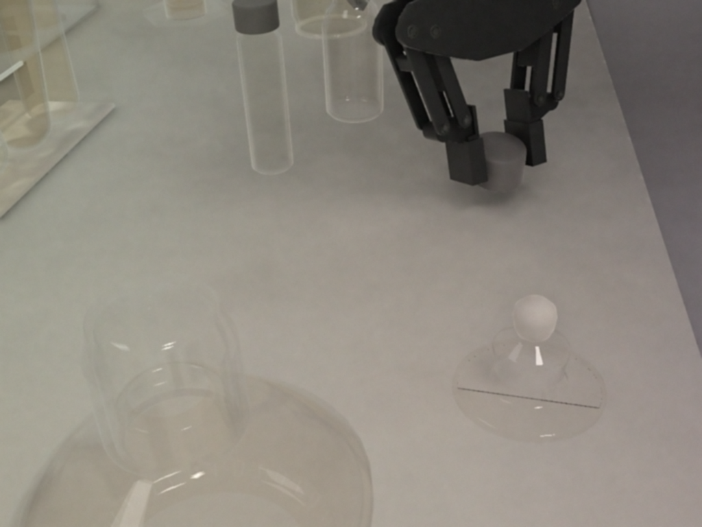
[INFO] farther from lens, the clear glassware at column 189, row 415 or point column 286, row 307: point column 286, row 307
[INFO] the clear vial at column 260, row 109 depth value: 0.39 m
[INFO] front-most of point column 686, row 359, point column 652, row 134: point column 686, row 359
[INFO] nearest pick (point column 140, row 228, point column 297, row 315): point column 297, row 315
[INFO] point column 75, row 291 range from camera: 0.34 m
[INFO] point column 525, row 18 camera range: 0.35 m
[INFO] point-to-point distance the clear vial at column 260, row 109–the clear glassware at column 189, row 415: 0.24 m
